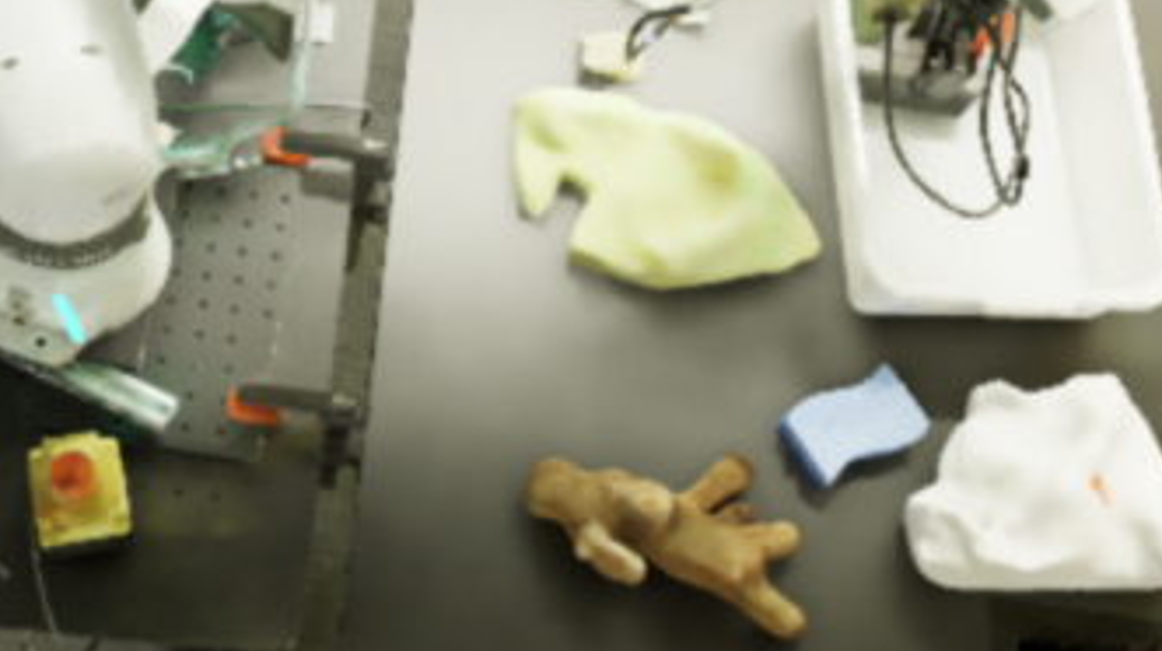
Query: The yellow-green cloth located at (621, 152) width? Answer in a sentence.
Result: Measured across, the yellow-green cloth located at (621, 152) comes to 0.16 metres.
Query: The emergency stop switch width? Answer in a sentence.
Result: Measured across, the emergency stop switch comes to 0.07 metres.
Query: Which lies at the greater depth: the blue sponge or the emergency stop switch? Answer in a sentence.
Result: Of the blue sponge and the emergency stop switch, the one sitting further away is the blue sponge.
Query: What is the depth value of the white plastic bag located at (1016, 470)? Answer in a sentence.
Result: The white plastic bag located at (1016, 470) has a depth from the camera of 1.22 metres.
